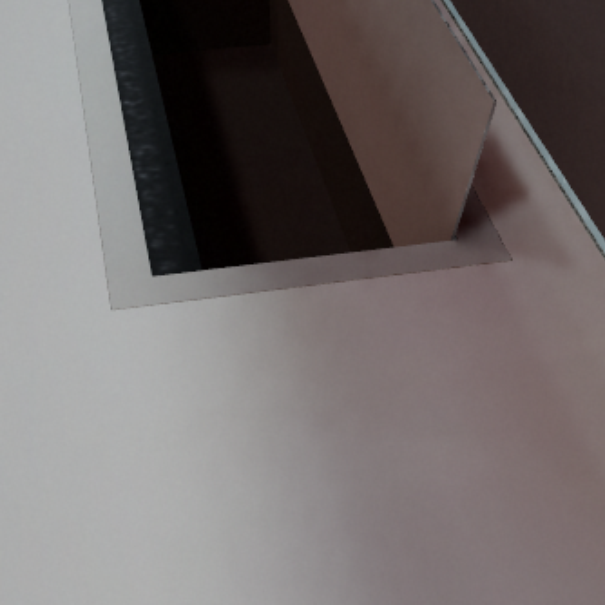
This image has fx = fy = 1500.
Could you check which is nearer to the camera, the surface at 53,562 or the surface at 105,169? The surface at 53,562.
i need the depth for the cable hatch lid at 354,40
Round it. 58 cm.
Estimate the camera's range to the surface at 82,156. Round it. 52 cm.
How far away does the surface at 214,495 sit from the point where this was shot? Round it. 38 cm.
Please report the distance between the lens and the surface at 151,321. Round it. 44 cm.
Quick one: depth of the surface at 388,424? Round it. 40 cm.
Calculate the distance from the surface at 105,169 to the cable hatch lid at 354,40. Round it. 13 cm.
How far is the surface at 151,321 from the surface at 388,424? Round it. 8 cm.
